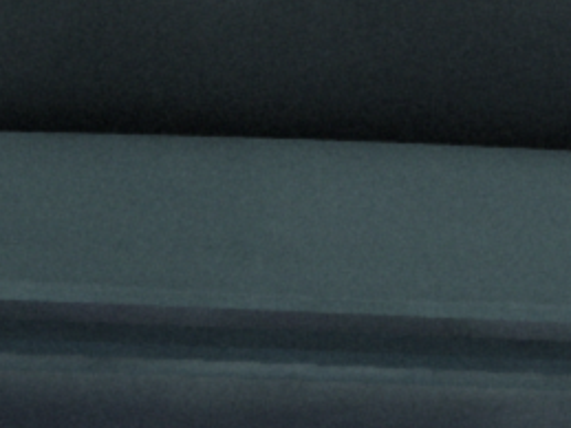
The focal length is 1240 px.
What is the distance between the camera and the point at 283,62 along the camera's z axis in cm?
13.4

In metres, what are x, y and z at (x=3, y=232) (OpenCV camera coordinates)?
(-0.024, 0.002, 0.109)

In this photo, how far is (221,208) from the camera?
116 mm

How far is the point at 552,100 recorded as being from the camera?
0.444ft

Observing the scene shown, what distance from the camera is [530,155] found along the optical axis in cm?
13.1

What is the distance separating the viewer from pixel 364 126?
0.137 metres

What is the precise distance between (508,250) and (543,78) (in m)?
0.032

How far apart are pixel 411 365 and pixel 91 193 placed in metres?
0.053

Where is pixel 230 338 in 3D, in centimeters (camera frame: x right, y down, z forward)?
(-0.3, 0.7, 7.3)

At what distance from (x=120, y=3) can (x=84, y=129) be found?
0.015 m

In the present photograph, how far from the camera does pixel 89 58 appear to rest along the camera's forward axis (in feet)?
0.441

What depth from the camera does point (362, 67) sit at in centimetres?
13.4

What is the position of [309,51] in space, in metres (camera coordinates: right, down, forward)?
(0.003, -0.017, 0.134)

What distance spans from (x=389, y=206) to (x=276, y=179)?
12mm

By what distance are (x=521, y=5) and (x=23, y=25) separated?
53 mm

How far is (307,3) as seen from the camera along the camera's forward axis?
5.18 inches

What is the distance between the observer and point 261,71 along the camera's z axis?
0.442 feet
